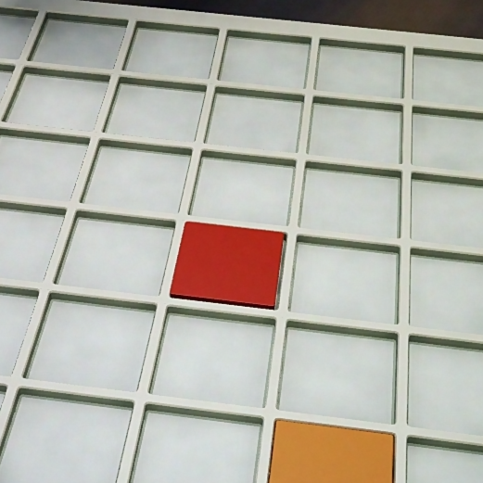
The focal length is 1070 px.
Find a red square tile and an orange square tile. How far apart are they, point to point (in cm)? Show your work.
Red square tile: pixel (232, 280), depth: about 26.4 cm
Orange square tile: pixel (324, 465), depth: about 22.9 cm
Gap across the image: about 4.4 cm
Depth gap = 26.4 - 22.9 = 3.5 cm
Straight-line distance = sqrt(gap across the image^2 + depth gap^2) = sqrt(4.4^2 + 3.5^2) = 5.6 cm
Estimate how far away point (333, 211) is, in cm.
28.6
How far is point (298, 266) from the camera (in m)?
0.272
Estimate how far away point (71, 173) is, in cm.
29.4
